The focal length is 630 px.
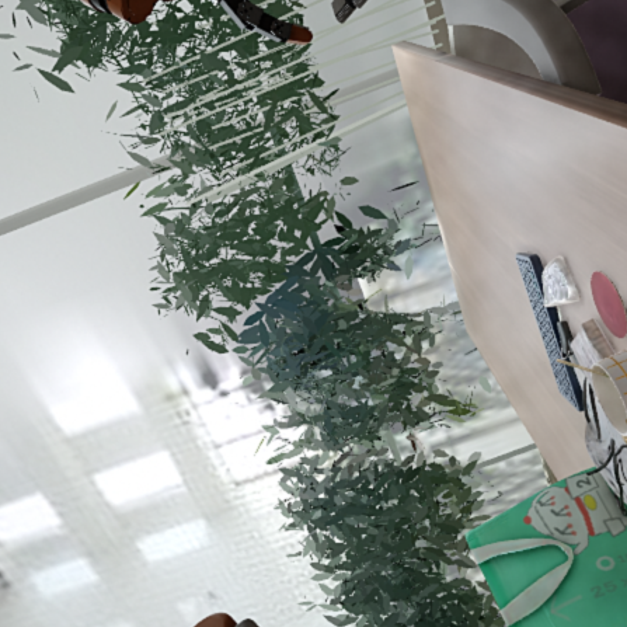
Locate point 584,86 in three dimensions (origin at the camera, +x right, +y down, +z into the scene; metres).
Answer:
(0.343, -0.288, 0.798)

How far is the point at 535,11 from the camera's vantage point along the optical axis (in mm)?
822

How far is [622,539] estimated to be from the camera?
0.943m

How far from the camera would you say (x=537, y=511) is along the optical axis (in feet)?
3.359

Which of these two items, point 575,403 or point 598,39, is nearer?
point 575,403

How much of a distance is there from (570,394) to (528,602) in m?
0.338

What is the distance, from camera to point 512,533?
3.368 feet

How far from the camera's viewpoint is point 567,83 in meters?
0.800

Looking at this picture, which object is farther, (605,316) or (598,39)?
(598,39)

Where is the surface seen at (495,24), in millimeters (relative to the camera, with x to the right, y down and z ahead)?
(267, -424, 922)

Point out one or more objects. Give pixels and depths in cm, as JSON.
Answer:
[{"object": "green tote bag", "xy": [582, 591], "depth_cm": 91.1}]

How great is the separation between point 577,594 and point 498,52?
1041 millimetres

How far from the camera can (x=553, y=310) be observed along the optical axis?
1013 millimetres

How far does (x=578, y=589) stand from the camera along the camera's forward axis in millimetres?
913

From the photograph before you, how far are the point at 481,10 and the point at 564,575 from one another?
2.791ft

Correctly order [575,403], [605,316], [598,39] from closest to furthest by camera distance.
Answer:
[605,316], [575,403], [598,39]

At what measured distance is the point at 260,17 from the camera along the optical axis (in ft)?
2.655

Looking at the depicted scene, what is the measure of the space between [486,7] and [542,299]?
0.456 metres
